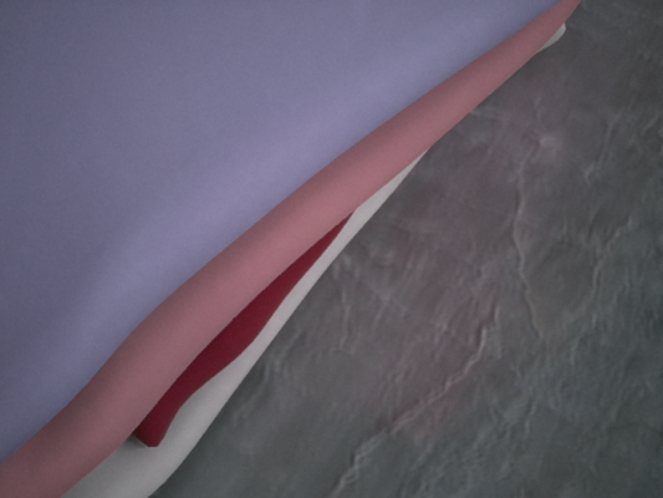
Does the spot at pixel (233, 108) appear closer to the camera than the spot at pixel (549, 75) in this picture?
yes
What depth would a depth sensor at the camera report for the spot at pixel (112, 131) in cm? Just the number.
34.5
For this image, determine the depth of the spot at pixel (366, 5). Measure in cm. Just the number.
36.5
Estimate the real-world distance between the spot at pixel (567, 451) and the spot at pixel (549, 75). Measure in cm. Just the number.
11.4
